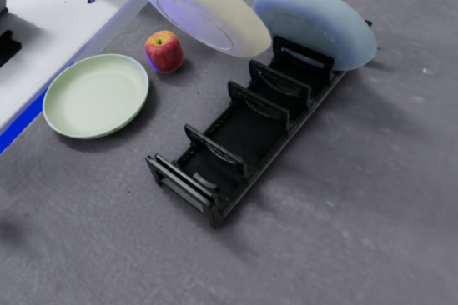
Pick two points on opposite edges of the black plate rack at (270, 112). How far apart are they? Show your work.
True size ≈ 30.3 cm
Edges: (179, 195), (303, 45)
Apparent size = √((303 - 179)² + (195 - 45)²) = 195 px
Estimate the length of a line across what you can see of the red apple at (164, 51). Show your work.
True size ≈ 7.5 cm
Edges: (155, 33), (173, 70)
Apparent size = √((173 - 155)² + (70 - 33)²) = 41 px
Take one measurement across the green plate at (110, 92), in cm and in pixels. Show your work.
True size ≈ 19.5 cm
Edges: (46, 121), (145, 72)
Apparent size = √((145 - 46)² + (121 - 72)²) = 110 px
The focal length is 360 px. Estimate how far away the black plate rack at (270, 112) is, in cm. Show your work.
Depth = focal length · true size / apparent size = 360 · 30.3 / 195 = 55.9 cm
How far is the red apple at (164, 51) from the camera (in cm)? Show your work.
Depth = focal length · true size / apparent size = 360 · 7.5 / 41 = 65.9 cm
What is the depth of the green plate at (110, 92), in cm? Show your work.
Depth = focal length · true size / apparent size = 360 · 19.5 / 110 = 63.8 cm
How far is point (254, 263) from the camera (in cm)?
45.4
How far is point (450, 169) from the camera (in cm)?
48.4
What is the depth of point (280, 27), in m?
0.551
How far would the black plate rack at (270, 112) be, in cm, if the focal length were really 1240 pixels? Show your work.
Depth = focal length · true size / apparent size = 1240 · 30.3 / 195 = 192.7 cm
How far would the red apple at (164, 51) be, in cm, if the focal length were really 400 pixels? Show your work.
Depth = focal length · true size / apparent size = 400 · 7.5 / 41 = 73.2 cm
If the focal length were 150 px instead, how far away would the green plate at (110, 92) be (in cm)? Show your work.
Depth = focal length · true size / apparent size = 150 · 19.5 / 110 = 26.6 cm
